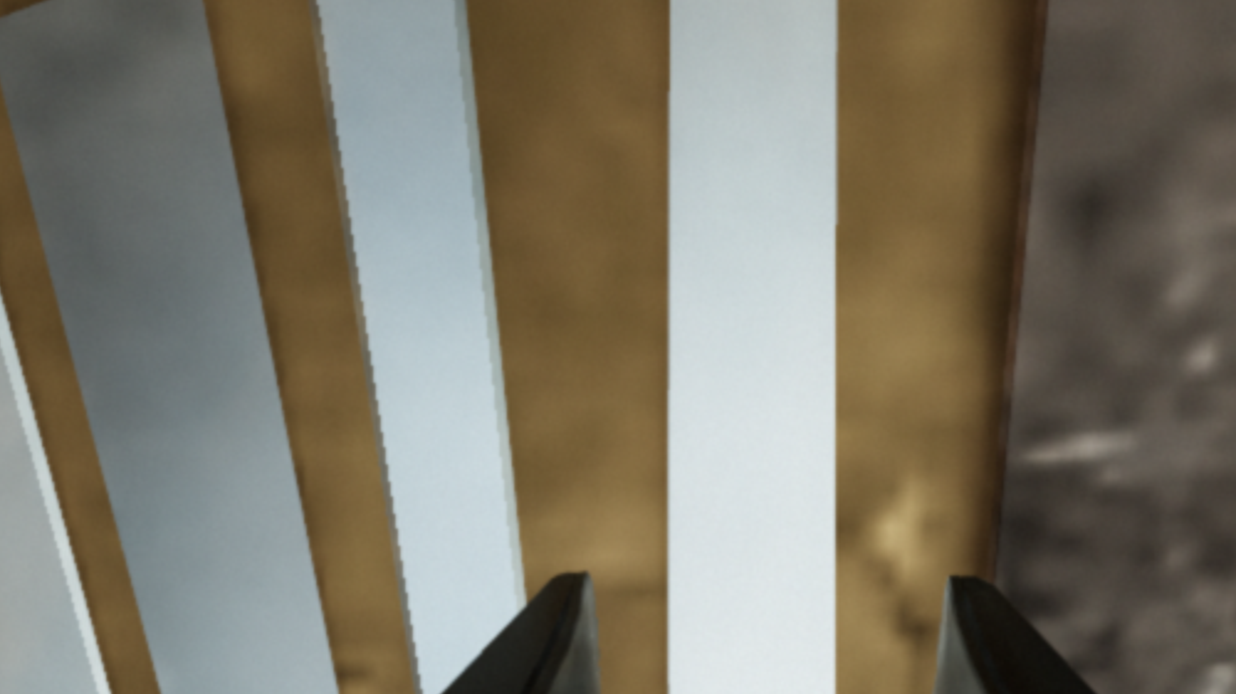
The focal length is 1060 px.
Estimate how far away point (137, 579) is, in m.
0.14
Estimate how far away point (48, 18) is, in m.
0.11
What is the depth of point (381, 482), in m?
0.14
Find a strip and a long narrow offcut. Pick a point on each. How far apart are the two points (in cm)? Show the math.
Strip: pixel (441, 290), depth ≈ 12.9 cm
Long narrow offcut: pixel (218, 643), depth ≈ 14.6 cm
Offset in the image plane ≈ 6.0 cm
Depth offset = 14.6 − 12.9 = 1.7 cm
Straight-line distance = √(offset in the image plane² + depth offset²) = √(6.0² + 1.7²) = 6.2 cm
